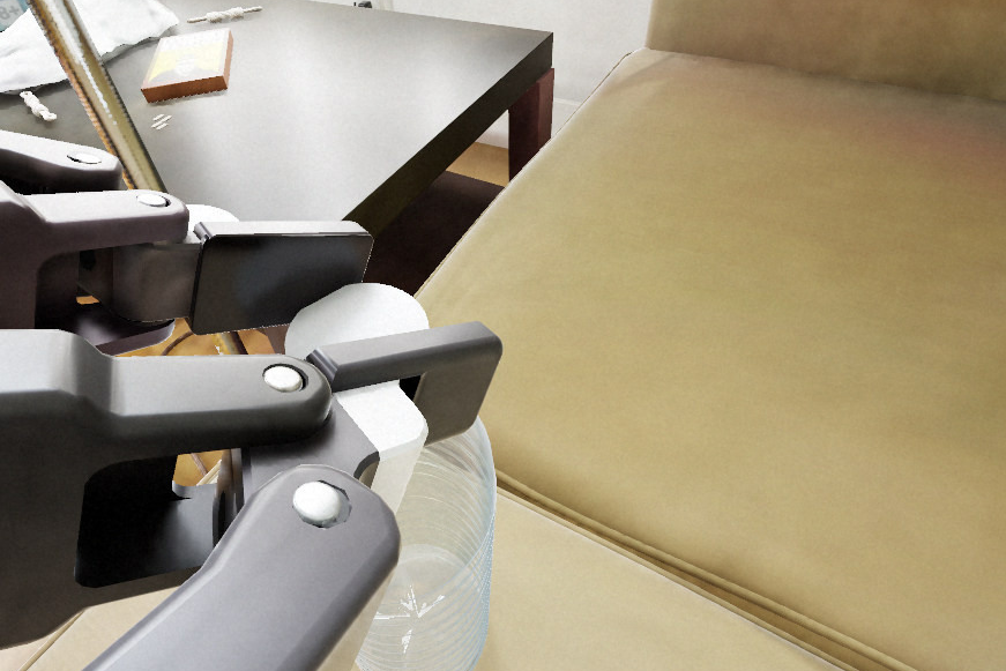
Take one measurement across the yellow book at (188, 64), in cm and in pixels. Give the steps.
True span ≈ 11.3 cm
Edges: (148, 71), (232, 57)
Span in the image = √((232 - 148)² + (71 - 57)²) = 85 px
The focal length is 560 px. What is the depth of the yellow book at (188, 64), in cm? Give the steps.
Distance = focal length × true span / span in the image = 560 × 11.3 / 85 = 74.4 cm
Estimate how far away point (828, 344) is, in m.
0.36
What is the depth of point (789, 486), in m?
0.30
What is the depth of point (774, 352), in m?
0.36
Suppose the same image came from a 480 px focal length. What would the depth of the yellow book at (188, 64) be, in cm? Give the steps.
Distance = focal length × true span / span in the image = 480 × 11.3 / 85 = 63.8 cm
